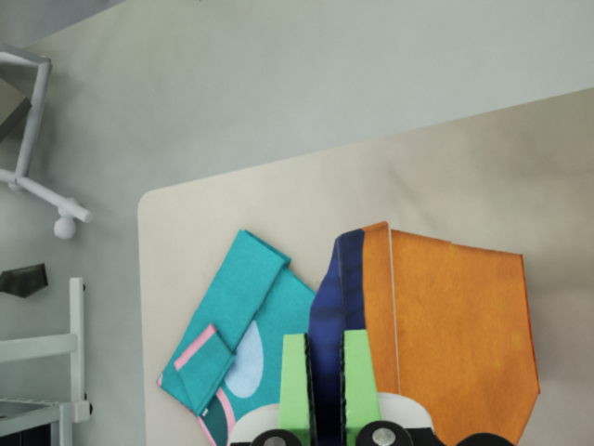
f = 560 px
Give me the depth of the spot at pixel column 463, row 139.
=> 0.62 metres
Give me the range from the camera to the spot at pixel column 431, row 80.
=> 1.54 metres
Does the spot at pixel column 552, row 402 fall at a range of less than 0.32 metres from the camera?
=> no
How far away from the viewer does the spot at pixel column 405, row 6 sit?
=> 1.60 metres
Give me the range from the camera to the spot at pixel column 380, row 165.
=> 0.67 metres
